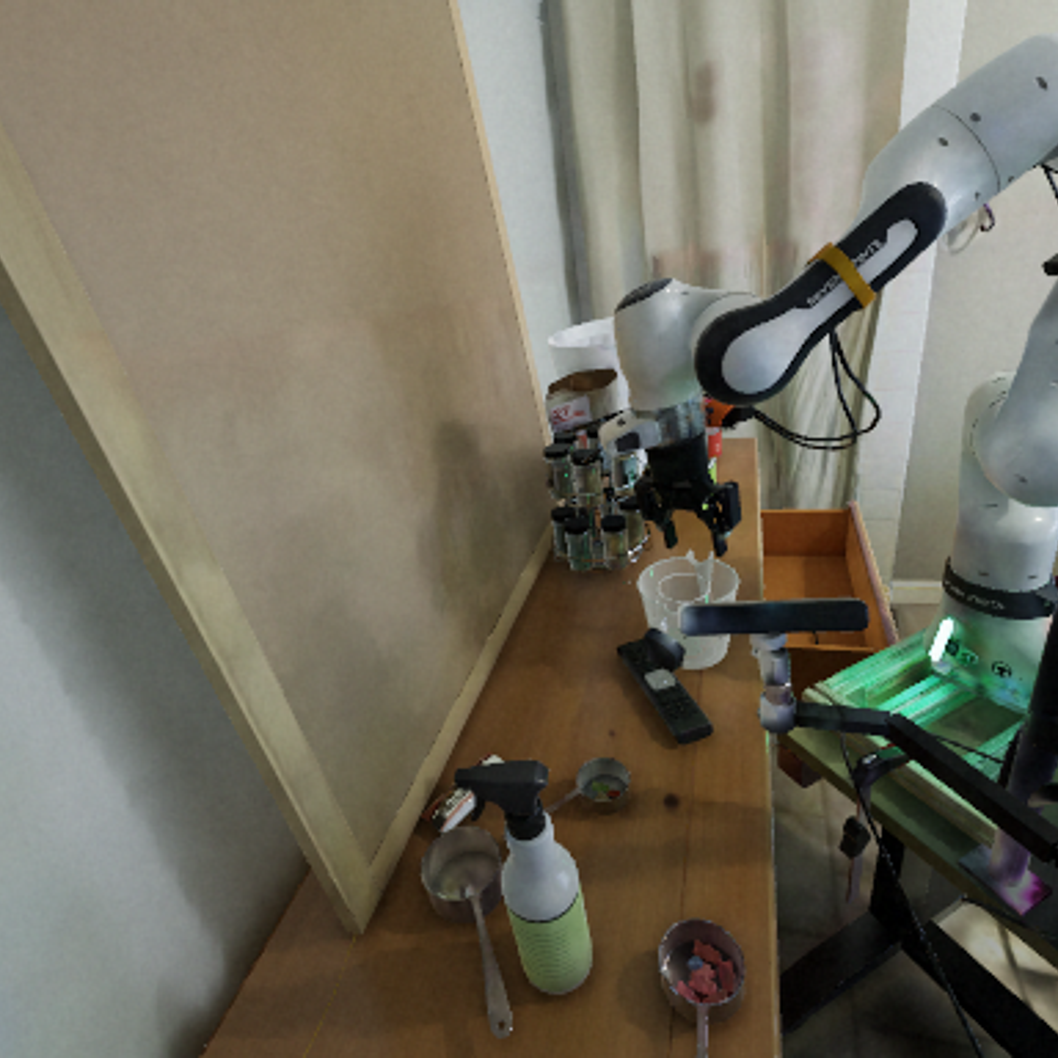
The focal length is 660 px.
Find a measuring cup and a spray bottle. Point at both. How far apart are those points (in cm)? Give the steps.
Measuring cup: at (676, 949), depth: about 61.2 cm
Spray bottle: at (555, 896), depth: about 53.8 cm
Gap in the image plane: about 14.7 cm
Depth gap = 61.2 - 53.8 = 7.4 cm
Total distance = sqrt(gap in the image plane^2 + depth gap^2) = sqrt(14.7^2 + 7.4^2) = 16.5 cm
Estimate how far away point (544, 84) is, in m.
1.783
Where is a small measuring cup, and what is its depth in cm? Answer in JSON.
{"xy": [621, 775], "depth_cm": 78.6}
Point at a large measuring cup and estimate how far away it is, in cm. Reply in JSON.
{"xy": [472, 855], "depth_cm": 73.3}
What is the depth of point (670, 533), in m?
0.918
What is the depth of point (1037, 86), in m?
0.580
